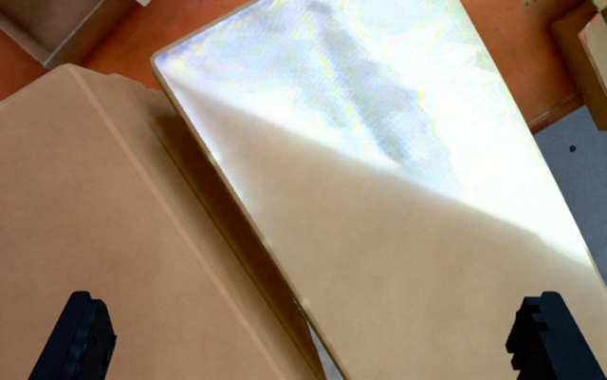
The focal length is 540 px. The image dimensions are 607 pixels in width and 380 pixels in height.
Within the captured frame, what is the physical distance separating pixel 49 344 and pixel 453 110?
156 mm

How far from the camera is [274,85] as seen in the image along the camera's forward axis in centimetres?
19.1

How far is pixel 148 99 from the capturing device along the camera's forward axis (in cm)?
30.2

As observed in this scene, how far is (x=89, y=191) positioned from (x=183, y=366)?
73 millimetres

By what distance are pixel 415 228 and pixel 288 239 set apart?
0.048 m

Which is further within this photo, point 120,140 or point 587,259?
point 587,259

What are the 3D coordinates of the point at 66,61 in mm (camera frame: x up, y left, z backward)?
(99, 183, -417)

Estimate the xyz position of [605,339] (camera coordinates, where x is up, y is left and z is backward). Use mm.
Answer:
(-61, -123, -220)

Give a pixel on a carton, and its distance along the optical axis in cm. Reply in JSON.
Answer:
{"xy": [220, 213], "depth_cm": 30.3}

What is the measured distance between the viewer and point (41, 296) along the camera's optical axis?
19.3 cm

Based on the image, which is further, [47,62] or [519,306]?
[47,62]

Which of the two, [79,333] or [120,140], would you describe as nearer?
[79,333]

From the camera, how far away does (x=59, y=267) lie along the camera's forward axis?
0.193m

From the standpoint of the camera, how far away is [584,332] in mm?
218

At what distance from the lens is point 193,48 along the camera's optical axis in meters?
0.185

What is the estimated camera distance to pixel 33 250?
0.191 metres

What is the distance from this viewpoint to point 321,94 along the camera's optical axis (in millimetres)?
193

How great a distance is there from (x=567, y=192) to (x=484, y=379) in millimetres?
810
